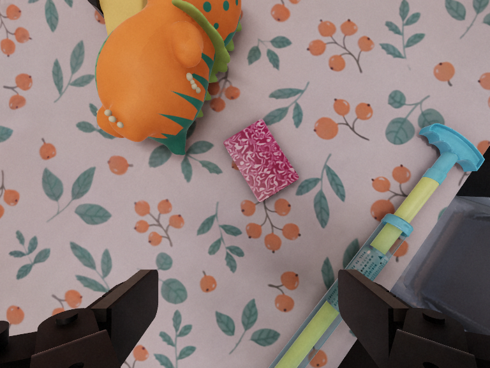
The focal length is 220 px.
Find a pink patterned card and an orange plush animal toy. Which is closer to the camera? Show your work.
Pink patterned card: at (256, 159), depth ≈ 27.6 cm
Orange plush animal toy: at (136, 59), depth ≈ 18.5 cm
Depths: 18.5 < 27.6
Closer: orange plush animal toy
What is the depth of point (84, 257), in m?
0.291
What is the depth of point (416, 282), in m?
0.460
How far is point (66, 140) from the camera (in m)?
0.295
